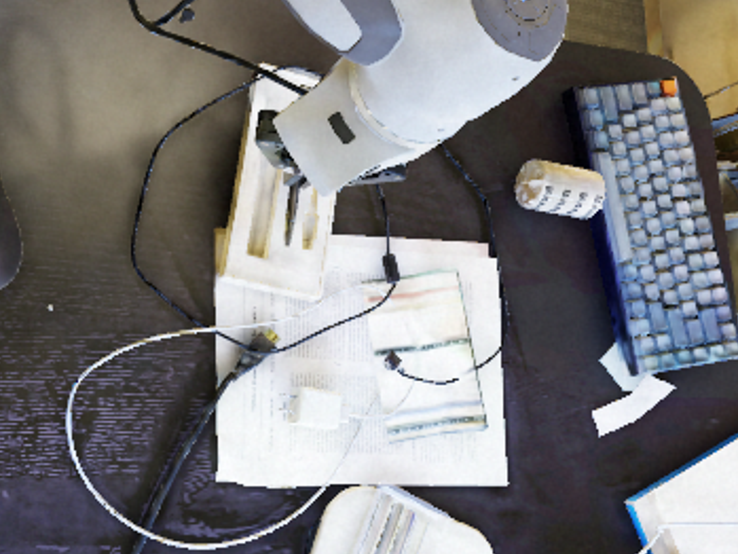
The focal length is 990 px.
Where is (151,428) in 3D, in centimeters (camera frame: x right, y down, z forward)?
(-17.9, 12.4, 81.7)

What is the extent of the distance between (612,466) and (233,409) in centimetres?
39.9

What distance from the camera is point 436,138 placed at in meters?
0.638

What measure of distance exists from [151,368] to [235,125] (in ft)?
0.767

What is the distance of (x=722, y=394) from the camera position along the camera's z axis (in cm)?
109.4

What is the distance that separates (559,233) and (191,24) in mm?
430

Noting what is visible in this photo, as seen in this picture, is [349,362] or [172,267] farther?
[349,362]

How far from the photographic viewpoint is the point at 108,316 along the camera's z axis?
0.817 meters

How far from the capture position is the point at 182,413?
2.727ft

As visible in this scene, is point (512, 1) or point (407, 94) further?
point (407, 94)

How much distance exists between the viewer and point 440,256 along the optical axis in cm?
96.2

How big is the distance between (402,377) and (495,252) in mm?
167

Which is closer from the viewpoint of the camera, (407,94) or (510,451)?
(407,94)

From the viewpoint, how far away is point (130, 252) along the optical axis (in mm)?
833

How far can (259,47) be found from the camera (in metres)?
0.919

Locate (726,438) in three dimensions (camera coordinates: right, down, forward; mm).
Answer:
(376, 169, 1085)

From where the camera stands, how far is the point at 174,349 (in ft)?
2.745
